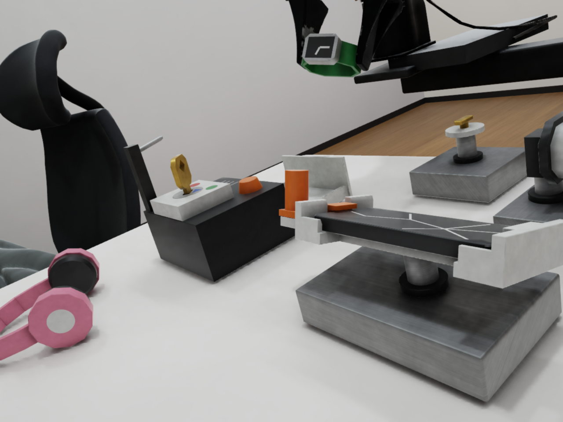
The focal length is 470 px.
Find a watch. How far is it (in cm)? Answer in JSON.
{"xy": [321, 46], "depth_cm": 43.4}
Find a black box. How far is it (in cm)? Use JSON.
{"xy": [208, 216], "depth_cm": 40.8}
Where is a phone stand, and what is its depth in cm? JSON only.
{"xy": [487, 304], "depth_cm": 24.4}
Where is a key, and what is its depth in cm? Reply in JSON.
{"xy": [184, 175], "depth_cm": 43.8}
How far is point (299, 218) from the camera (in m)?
0.293
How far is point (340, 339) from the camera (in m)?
0.294
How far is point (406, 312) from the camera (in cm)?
25.5
